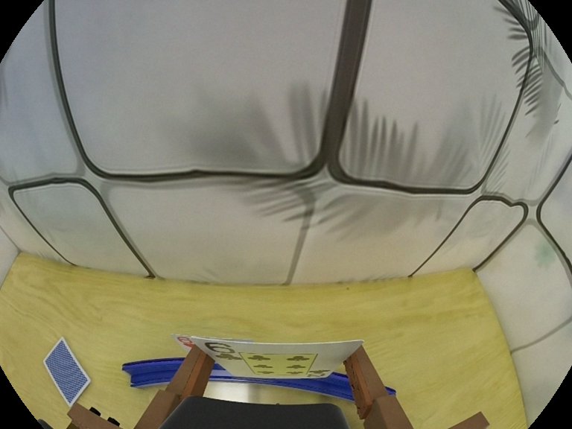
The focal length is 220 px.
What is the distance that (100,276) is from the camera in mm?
253

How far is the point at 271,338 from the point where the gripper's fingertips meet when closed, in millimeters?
173

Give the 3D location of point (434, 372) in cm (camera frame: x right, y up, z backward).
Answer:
(20.2, -21.5, -20.0)

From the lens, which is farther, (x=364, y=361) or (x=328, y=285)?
(x=328, y=285)

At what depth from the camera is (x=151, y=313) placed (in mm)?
235

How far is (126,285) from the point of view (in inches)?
10.01

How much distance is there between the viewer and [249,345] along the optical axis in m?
0.067

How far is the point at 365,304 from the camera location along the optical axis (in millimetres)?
281

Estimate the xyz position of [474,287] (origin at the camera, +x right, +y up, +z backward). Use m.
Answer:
(0.364, -0.140, -0.305)

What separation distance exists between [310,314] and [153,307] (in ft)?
0.685

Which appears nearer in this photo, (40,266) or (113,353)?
(113,353)

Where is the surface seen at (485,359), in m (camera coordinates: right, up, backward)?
(0.320, -0.233, -0.199)

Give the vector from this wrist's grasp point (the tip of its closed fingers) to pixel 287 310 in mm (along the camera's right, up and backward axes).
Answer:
(6, -59, -180)

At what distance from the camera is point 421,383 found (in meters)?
0.191

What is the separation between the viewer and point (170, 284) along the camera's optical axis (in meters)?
0.271

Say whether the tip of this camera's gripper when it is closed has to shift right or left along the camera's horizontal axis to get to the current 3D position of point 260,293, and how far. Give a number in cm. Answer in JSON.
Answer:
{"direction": "left", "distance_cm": 3.0}

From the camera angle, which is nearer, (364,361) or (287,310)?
(364,361)

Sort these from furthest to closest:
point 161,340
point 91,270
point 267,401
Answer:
point 91,270
point 161,340
point 267,401

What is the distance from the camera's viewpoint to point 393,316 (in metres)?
0.267

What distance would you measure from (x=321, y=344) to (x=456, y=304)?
367mm

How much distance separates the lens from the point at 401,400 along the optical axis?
0.585 ft

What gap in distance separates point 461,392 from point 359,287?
239 millimetres

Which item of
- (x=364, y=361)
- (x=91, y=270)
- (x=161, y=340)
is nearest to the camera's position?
(x=364, y=361)

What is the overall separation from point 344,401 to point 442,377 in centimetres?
15.0

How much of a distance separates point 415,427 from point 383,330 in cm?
15.0

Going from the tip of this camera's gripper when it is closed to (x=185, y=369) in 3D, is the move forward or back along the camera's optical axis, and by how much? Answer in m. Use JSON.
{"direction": "back", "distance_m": 0.020}

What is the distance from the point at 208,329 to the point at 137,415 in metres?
0.150
